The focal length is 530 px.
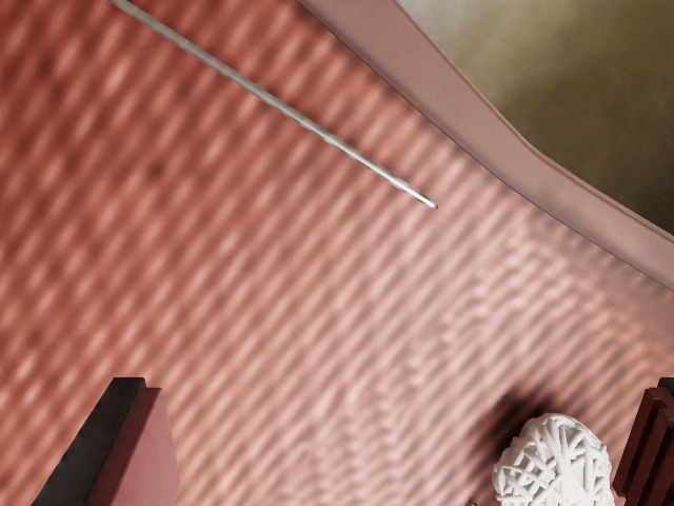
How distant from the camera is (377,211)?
0.467 feet

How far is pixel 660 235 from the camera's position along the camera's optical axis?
0.147m

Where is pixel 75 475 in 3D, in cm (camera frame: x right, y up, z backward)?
(-3.2, -2.7, -6.4)

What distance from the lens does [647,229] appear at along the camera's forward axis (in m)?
0.146

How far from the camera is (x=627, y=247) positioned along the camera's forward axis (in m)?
0.148

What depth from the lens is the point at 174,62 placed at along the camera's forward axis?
0.129 meters

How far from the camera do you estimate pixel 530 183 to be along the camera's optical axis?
0.463 feet

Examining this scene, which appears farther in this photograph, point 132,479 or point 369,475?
point 369,475

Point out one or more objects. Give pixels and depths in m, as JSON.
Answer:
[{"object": "grey metal knitting needle", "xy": [373, 167], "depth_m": 0.135}]

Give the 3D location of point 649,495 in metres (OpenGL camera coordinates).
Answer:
(0.047, -0.037, -0.080)

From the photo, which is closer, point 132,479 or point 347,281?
point 132,479

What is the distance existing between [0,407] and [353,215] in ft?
0.380

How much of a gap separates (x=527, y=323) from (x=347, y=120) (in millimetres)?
77

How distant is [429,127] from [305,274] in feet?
0.167

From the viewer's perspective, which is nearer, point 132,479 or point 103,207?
point 132,479

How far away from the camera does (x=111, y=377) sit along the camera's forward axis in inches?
6.02

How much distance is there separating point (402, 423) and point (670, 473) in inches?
3.72

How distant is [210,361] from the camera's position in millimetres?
153
